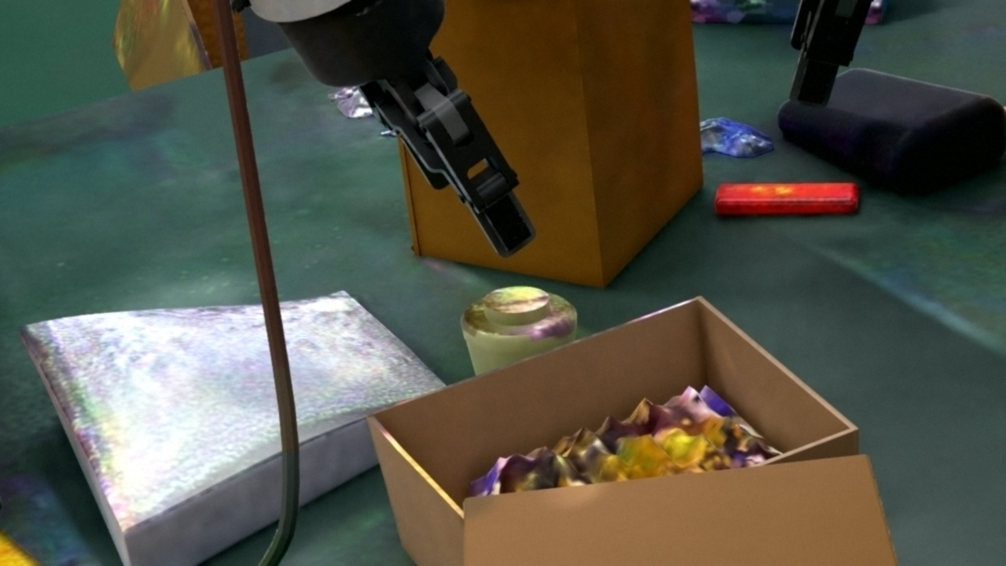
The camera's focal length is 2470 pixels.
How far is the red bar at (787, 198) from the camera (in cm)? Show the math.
True span ≈ 8.2 cm
Edges: (715, 199), (857, 198)
Span in the image = sqrt((857 - 715)^2 + (199 - 198)^2) = 142 px
Distance = focal length * true span / span in the image = 2470 * 8.2 / 142 = 142.6 cm
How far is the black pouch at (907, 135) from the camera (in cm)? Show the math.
True span ≈ 14.0 cm
Edges: (779, 107), (1001, 156)
Span in the image = sqrt((1001 - 779)^2 + (156 - 107)^2) = 227 px
Distance = focal length * true span / span in the image = 2470 * 14.0 / 227 = 152.3 cm
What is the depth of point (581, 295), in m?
1.377
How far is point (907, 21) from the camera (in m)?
1.640
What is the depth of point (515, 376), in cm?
119.2
